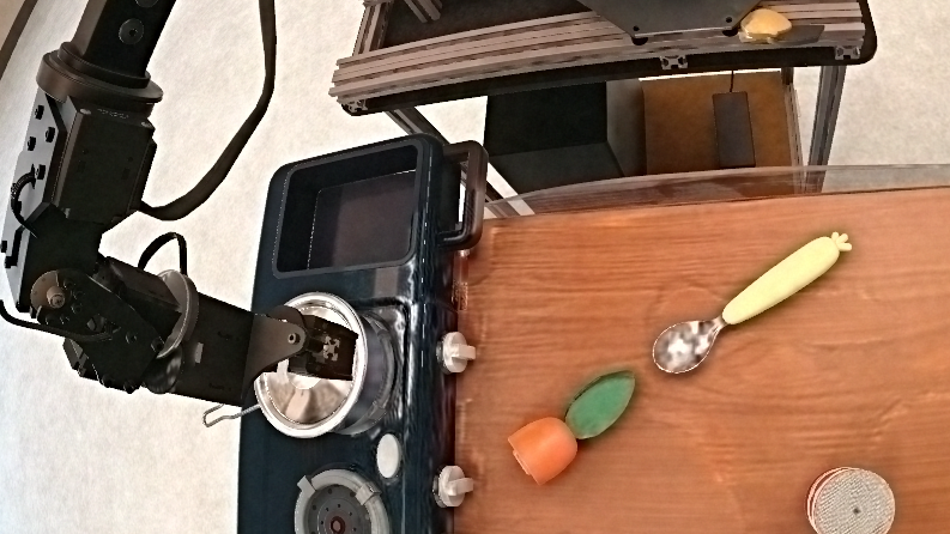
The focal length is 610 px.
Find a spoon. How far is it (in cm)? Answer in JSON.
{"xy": [679, 357], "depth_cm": 38.5}
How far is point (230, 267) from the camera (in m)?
1.500
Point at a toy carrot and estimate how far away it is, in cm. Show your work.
Position in the image: (546, 459)
Edge pixels: (520, 464), (633, 388)
Apparent span = √((633 - 520)² + (464 - 388)²) = 136 px
True span ≈ 8.6 cm
Depth = focal length × true span / apparent span = 610 × 8.6 / 136 = 38.6 cm
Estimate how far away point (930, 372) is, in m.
0.331
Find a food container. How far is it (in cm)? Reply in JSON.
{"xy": [846, 525], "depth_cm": 27.2}
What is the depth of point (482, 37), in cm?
49.8
